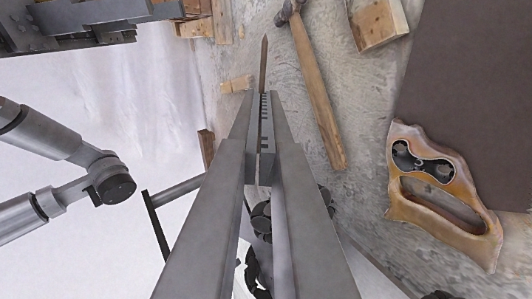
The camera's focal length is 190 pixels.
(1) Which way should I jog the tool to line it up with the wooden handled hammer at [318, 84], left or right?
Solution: Right
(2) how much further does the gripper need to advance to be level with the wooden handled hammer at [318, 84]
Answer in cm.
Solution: About 24.7cm
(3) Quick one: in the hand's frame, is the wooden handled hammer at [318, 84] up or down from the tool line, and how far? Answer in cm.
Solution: Down 5.7cm
